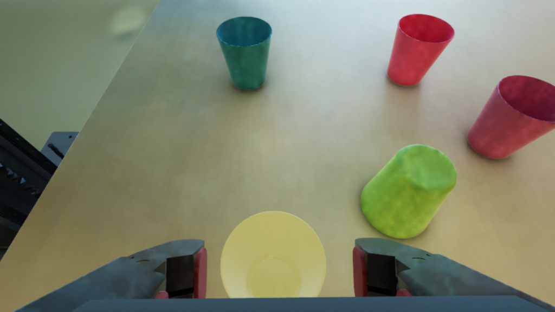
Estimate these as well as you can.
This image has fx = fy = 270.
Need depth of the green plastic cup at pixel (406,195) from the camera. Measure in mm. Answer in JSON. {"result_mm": 244}
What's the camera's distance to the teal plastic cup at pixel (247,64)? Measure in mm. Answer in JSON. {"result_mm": 377}
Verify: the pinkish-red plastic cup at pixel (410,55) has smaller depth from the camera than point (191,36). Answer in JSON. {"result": true}
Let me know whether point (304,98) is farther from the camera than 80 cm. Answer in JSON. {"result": false}
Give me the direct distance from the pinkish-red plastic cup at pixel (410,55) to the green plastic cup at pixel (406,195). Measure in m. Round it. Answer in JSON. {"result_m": 0.24}
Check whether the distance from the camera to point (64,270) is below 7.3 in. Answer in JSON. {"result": false}
